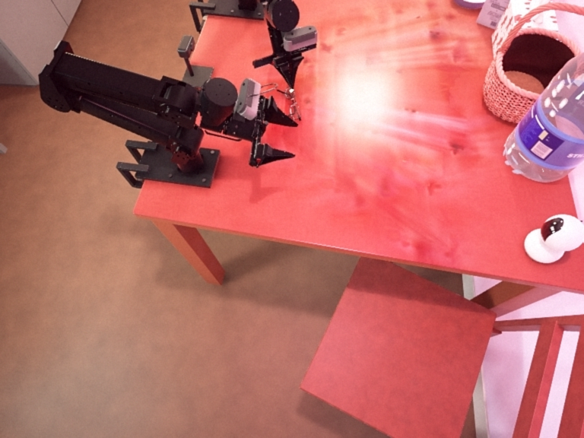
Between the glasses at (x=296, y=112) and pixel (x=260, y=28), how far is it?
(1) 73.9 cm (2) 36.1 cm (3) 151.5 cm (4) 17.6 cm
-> 2
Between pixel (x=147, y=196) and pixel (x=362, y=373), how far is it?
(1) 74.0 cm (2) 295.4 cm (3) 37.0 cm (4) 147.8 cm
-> 1
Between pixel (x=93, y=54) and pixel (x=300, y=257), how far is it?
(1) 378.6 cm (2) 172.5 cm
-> 2
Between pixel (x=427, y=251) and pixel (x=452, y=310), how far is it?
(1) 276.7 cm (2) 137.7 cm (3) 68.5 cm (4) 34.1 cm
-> 4
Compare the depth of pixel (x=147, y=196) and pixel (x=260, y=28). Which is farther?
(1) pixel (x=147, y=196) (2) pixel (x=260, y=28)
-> 2
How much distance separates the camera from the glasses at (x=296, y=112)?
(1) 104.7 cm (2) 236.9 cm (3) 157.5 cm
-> 1
